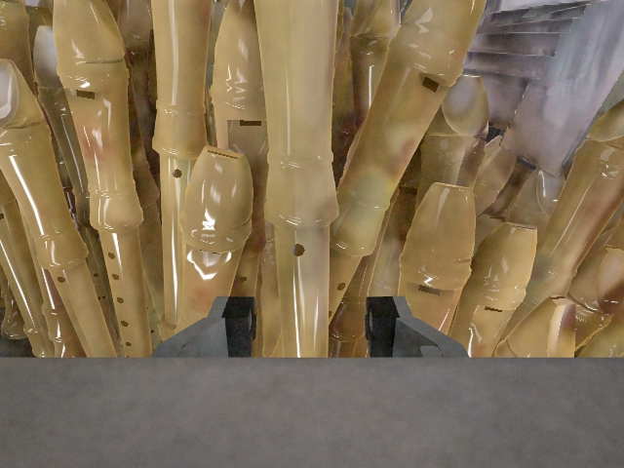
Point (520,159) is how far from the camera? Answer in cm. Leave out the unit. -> 27.5
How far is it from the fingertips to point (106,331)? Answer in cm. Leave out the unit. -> 23.0
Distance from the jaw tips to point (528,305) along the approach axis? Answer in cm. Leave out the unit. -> 6.7
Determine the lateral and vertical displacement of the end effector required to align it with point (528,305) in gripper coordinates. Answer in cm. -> right 13.1 / down 4.1
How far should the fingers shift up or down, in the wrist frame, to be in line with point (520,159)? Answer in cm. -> up 3.3
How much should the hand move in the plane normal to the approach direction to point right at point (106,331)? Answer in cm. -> left 16.3 / down 10.3
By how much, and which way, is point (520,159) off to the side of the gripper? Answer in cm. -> right 14.7
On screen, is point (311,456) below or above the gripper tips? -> below
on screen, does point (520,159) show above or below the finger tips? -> above
